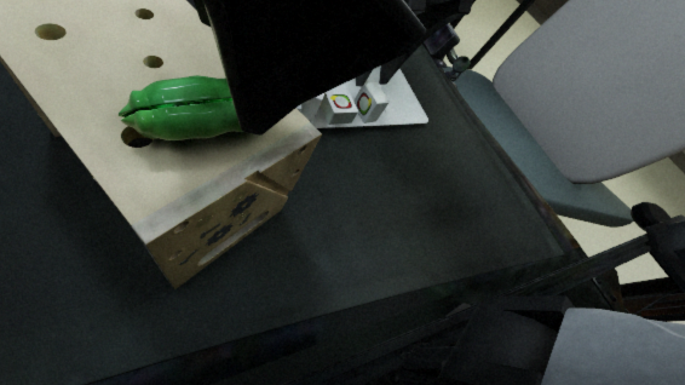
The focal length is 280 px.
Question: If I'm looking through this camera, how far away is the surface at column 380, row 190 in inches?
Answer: 14.3

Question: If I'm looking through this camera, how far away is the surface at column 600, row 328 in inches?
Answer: 6.0

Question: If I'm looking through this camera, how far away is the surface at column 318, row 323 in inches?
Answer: 10.0

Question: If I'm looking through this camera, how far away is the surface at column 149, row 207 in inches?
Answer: 4.9

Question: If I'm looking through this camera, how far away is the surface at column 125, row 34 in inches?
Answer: 6.6

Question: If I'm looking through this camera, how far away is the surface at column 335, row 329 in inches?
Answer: 10.2

